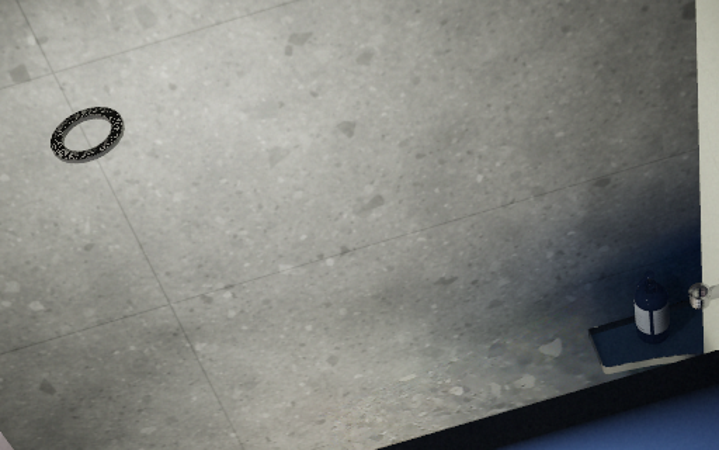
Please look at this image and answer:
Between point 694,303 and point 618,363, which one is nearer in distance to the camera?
point 694,303

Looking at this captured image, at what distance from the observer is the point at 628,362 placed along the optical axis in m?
2.739

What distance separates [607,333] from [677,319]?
0.510 feet

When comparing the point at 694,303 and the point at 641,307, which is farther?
the point at 641,307

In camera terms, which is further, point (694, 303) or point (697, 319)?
point (697, 319)

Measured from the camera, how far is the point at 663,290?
2.671 m

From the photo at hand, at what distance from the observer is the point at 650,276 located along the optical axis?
2629 millimetres

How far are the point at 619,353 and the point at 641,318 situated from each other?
10.3 cm

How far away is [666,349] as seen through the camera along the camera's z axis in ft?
8.990

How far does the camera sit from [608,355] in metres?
2.761

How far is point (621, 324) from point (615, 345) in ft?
0.176

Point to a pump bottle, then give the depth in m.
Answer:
(659, 311), 2.670 m

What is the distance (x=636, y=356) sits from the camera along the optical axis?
9.002 feet

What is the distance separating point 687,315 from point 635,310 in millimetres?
153

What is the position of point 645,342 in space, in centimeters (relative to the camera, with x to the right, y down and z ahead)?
(62.1, 25.5, 275.8)

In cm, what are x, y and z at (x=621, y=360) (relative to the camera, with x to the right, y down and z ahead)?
(56.6, 29.3, 274.5)

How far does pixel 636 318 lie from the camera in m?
2.724

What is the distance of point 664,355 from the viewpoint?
273.1cm
